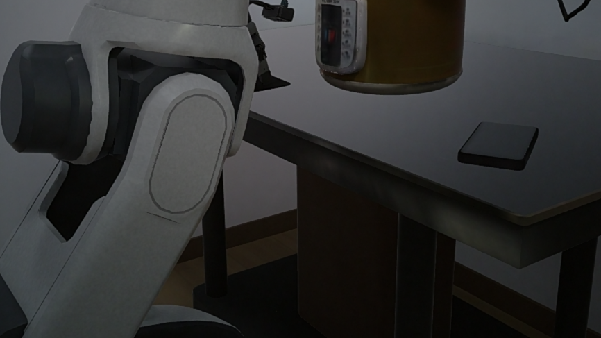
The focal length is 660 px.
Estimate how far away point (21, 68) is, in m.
0.795
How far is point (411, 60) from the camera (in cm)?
115.6
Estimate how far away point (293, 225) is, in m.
2.384
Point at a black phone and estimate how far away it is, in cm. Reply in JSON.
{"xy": [497, 141], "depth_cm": 89.0}
